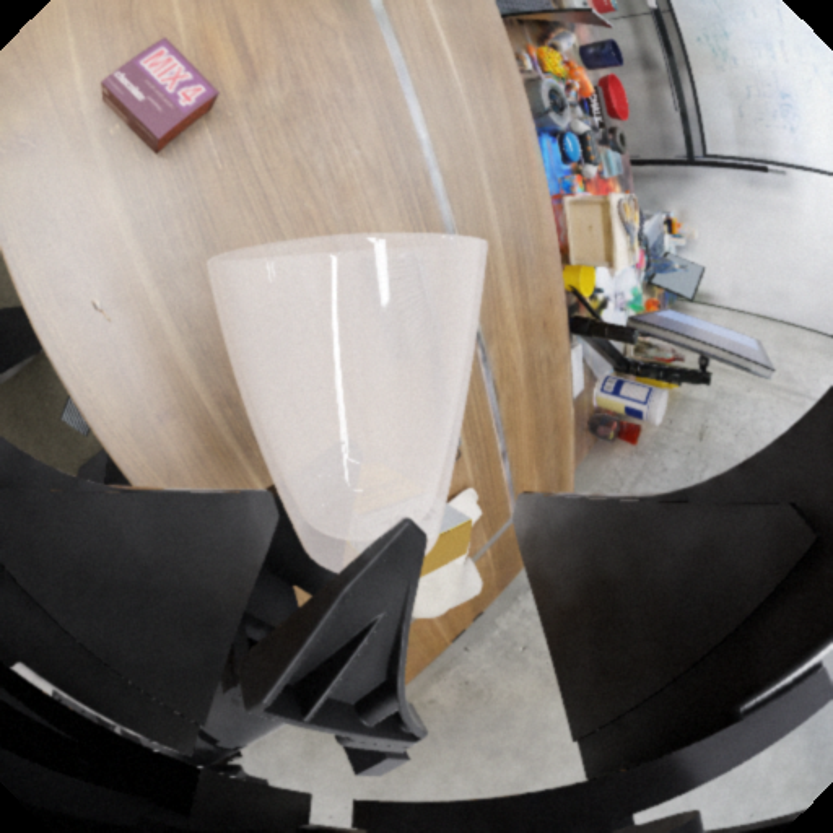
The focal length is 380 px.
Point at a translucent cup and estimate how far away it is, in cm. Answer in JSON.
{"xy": [391, 334], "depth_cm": 8.1}
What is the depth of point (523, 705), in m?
0.625
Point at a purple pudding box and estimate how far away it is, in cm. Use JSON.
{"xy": [153, 109], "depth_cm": 17.9}
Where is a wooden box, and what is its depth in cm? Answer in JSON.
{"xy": [591, 225], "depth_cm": 62.3}
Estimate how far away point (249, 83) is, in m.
0.243
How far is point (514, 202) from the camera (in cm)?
51.8
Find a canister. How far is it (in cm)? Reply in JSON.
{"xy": [653, 407], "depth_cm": 93.8}
